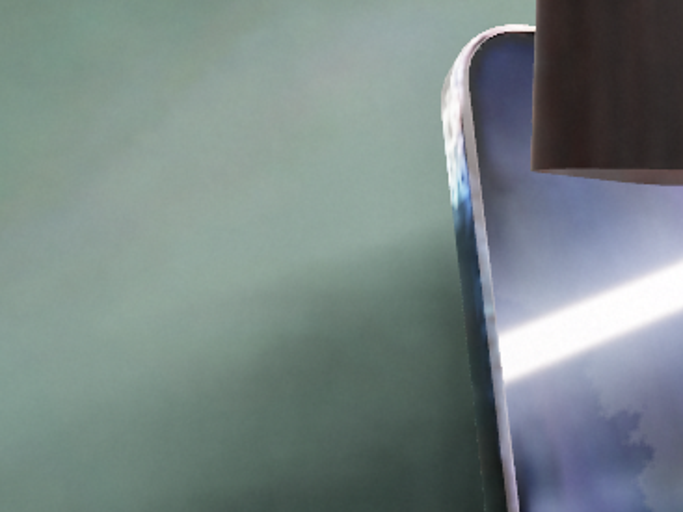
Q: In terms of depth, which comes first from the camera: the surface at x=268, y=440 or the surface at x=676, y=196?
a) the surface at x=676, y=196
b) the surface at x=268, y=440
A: a
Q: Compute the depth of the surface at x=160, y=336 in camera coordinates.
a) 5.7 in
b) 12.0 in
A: a
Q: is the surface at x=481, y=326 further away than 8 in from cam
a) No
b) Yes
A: a
